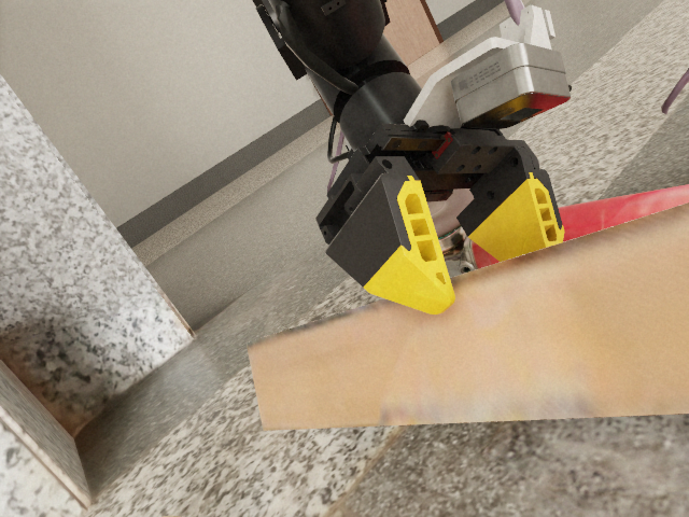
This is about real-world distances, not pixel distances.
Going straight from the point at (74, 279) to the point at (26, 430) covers 28.4 centimetres.
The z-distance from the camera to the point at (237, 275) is 112.8 centimetres.
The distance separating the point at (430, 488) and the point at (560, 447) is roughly 9.2 centimetres.
